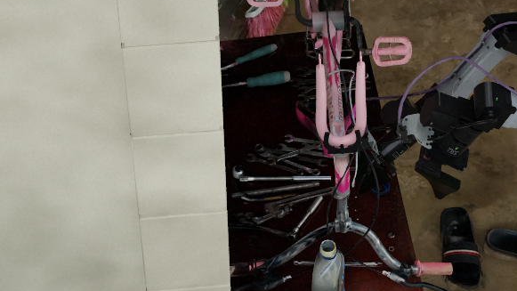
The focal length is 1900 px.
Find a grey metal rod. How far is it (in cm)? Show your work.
Position in the image: (271, 190)
Endpoints: (231, 196), (319, 183)
Size in pixels = √((319 - 231)² + (196 - 183)²) = 89 px
True size ≈ 20.0 cm
Depth = focal length × true size / size in pixels = 1900 × 20.0 / 89 = 427.0 cm
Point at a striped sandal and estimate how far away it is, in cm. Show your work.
Position in the image: (454, 232)
Endpoints: (441, 250), (478, 248)
Size in pixels = √((478 - 441)² + (250 - 248)²) = 37 px
True size ≈ 9.9 cm
Depth = focal length × true size / size in pixels = 1900 × 9.9 / 37 = 508.4 cm
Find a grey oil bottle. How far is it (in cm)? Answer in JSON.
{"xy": [332, 282], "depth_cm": 392.7}
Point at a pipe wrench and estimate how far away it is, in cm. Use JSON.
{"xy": [273, 209], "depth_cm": 423.8}
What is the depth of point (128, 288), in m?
3.225
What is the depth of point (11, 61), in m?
2.776
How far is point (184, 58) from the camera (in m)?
2.808
